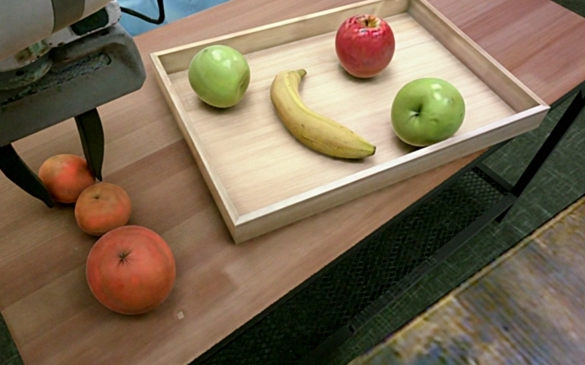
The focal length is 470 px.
Query: What distance separates the red apple at x=363, y=47 from the camera?
Result: around 0.598 metres
Query: What distance separates the yellow banana at x=337, y=134 from the camera?
Result: around 0.537 metres
Query: Which lies at the greater depth: the large orange fruit at x=114, y=277 or the green apple at x=430, y=109?
Result: the green apple
